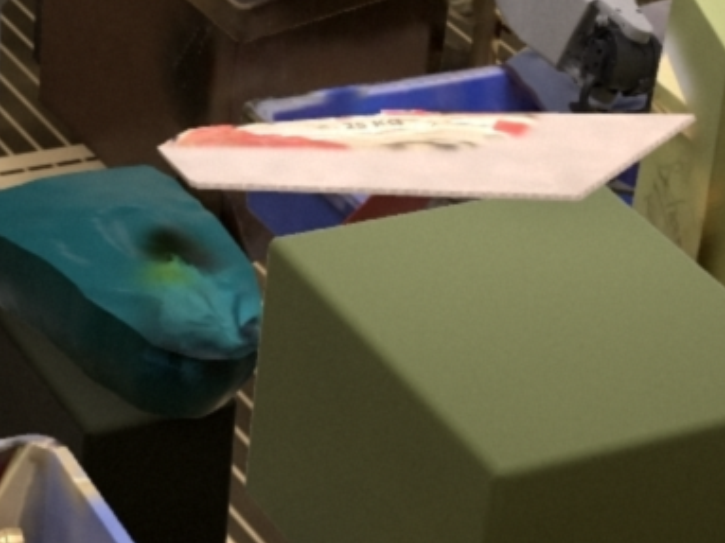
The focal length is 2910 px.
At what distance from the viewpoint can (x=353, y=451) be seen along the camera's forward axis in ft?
7.42

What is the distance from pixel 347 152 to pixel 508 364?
32.9 cm

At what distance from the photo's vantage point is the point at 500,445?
2103mm

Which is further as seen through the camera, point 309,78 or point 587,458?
point 309,78

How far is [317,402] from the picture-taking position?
230.1 centimetres

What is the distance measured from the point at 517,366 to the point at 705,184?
0.60 metres

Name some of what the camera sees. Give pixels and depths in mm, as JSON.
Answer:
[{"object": "teal cushion", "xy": [169, 339], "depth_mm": 2798}]

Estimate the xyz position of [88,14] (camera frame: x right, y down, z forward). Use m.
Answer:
(-0.380, -0.356, 4.032)

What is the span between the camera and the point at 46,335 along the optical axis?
116.24 inches

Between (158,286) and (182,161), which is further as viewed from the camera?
(158,286)

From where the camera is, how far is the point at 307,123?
97.99 inches

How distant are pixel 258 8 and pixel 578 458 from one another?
164.0 cm

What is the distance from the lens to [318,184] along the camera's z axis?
2.40 m

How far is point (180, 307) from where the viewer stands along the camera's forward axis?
2827 mm

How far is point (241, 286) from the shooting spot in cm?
285.9

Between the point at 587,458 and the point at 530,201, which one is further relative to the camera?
the point at 530,201

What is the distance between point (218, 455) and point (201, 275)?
0.675 feet

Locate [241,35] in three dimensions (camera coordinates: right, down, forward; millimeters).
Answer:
(-152, -297, 3659)
